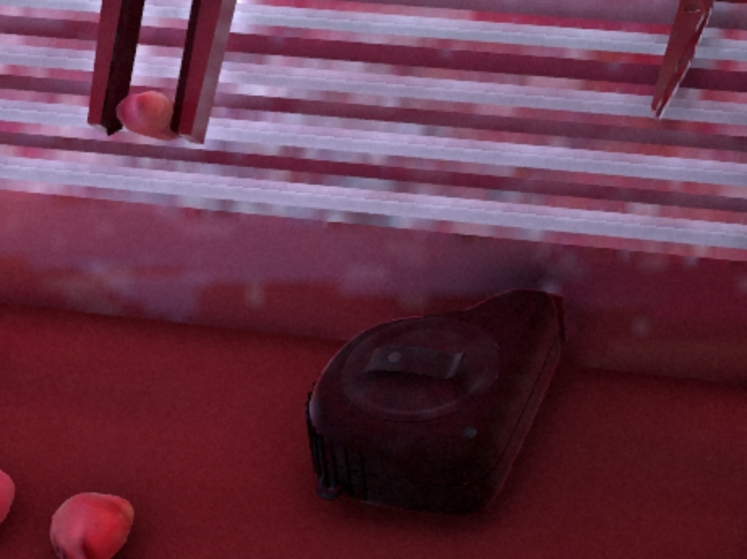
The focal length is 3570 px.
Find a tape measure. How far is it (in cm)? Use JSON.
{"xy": [422, 444], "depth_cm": 101.0}
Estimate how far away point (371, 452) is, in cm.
101.7
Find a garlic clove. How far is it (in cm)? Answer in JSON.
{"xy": [136, 117], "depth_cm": 104.7}
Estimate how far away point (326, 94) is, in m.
1.14
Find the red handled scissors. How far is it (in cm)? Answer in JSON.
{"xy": [695, 10], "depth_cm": 113.4}
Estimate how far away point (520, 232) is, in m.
1.06
